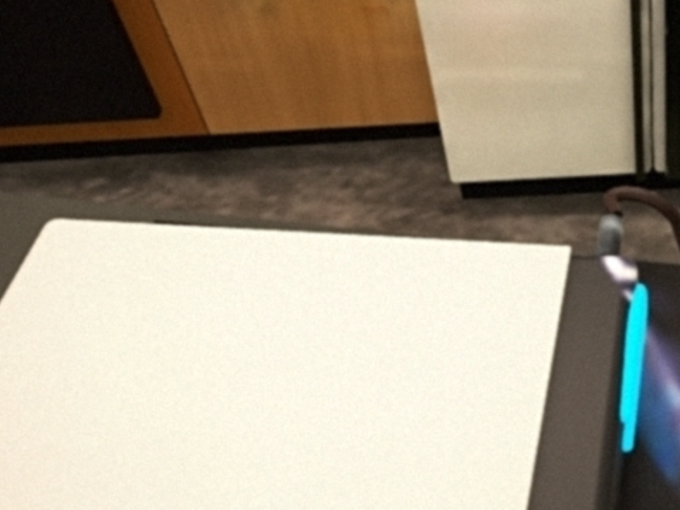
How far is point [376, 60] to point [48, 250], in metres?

Close to 1.37 m.

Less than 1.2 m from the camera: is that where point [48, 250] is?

Yep.

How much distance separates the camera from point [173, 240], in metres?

Its depth is about 0.50 m.

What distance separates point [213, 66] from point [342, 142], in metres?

Just about 0.31 m.

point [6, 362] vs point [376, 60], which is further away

My answer is point [376, 60].

